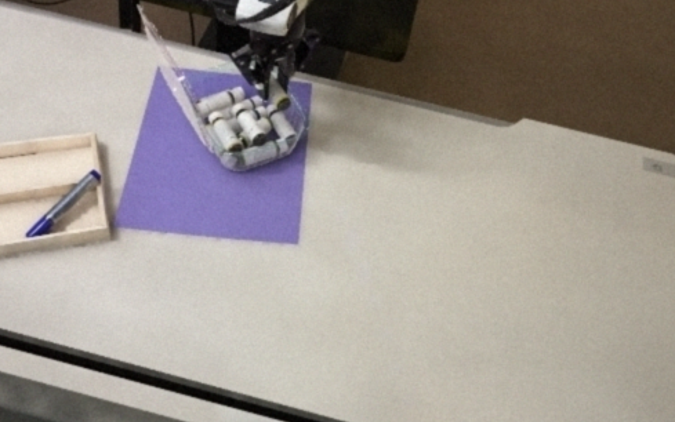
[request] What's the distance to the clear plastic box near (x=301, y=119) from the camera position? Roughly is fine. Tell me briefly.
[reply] Around 109 cm.
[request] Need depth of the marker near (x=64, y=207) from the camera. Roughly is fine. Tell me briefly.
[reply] That's 97 cm.
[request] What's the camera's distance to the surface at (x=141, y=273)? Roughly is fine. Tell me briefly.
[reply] Its depth is about 96 cm.
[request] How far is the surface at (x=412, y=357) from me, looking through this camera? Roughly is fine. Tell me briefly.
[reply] I'd say 94 cm.
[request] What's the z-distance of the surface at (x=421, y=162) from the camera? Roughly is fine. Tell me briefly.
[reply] It's about 114 cm away.
